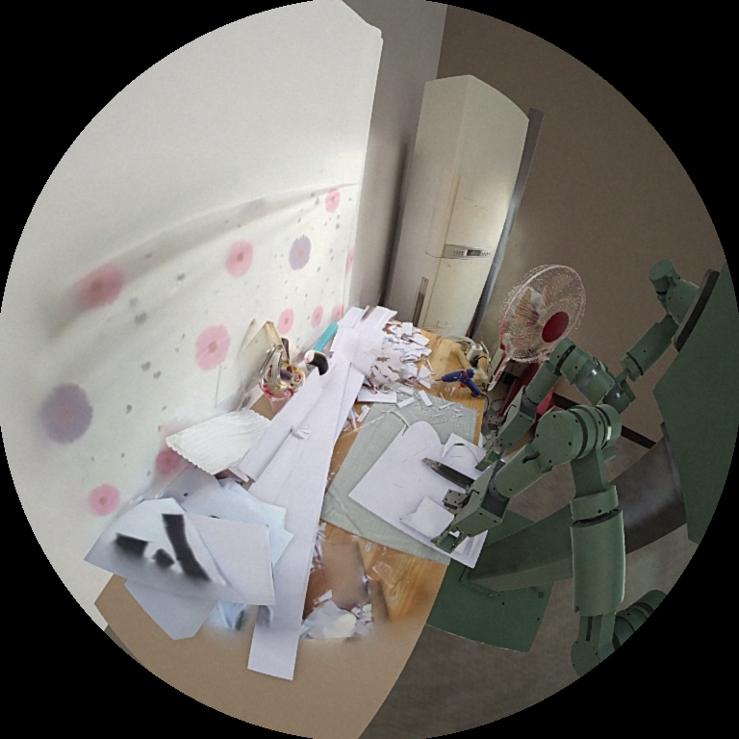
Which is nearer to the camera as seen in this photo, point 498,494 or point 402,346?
point 498,494

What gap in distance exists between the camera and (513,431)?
442 millimetres

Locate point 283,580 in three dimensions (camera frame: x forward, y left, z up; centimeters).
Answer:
(33.3, 15.4, -37.7)

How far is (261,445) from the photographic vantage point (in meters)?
0.485

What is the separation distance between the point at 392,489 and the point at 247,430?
1.121ft

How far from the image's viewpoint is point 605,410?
0.205 meters

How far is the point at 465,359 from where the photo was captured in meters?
0.857

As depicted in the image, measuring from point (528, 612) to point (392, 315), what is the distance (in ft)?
4.374

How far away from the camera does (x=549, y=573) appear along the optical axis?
0.361 metres

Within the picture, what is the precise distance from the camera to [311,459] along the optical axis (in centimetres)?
53.3

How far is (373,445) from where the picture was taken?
0.604 metres

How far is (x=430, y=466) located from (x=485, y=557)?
0.455m

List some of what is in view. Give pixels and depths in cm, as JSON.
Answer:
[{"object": "standing fan", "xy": [529, 315], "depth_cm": 78.1}, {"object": "grey cutting mat", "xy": [375, 527], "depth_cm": 45.4}]

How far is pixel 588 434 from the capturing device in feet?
0.603

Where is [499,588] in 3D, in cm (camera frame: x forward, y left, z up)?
(54.4, -42.3, -71.1)

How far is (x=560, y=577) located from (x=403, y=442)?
0.562 meters

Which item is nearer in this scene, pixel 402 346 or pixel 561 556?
pixel 561 556

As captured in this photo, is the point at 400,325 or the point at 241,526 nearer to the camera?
the point at 241,526
